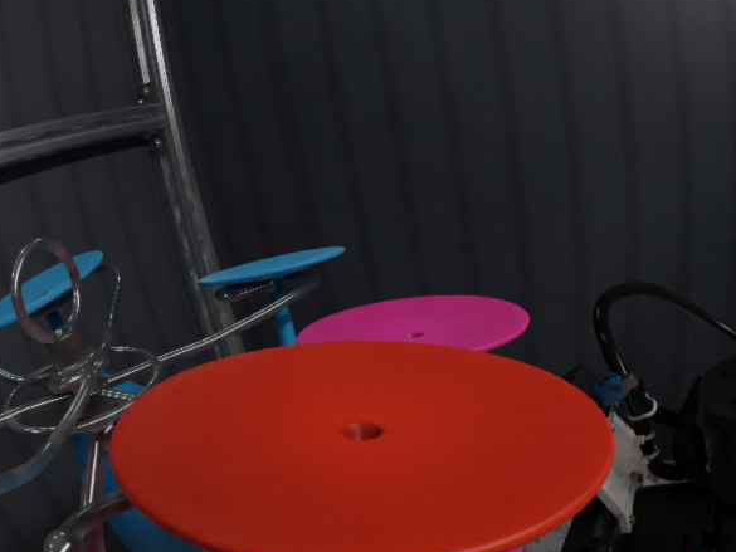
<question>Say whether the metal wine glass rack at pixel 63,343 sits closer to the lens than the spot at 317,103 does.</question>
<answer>Yes.</answer>
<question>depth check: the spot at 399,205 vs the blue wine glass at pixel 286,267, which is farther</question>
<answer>spot at 399,205</answer>
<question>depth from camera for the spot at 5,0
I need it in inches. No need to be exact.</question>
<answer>15</answer>
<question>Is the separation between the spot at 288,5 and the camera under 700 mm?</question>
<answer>Yes.</answer>
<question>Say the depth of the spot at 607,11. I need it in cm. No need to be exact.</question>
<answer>40</answer>
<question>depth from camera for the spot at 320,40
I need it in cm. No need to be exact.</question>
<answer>50</answer>
